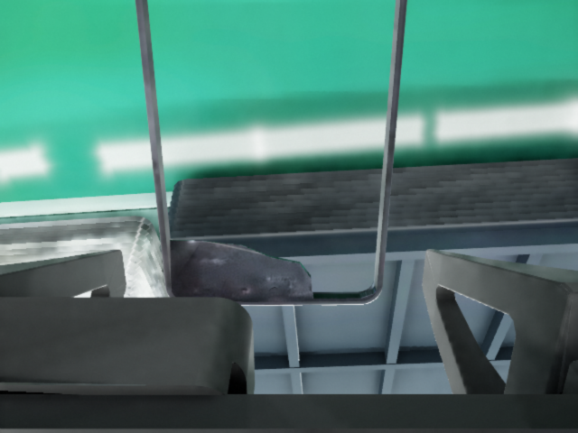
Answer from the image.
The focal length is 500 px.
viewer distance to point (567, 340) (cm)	8.9
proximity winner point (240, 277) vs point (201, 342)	point (201, 342)
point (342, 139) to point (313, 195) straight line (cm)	5.6
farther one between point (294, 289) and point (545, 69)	point (545, 69)
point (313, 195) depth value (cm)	41.8
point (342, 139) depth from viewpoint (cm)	42.9
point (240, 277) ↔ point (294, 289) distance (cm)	2.0
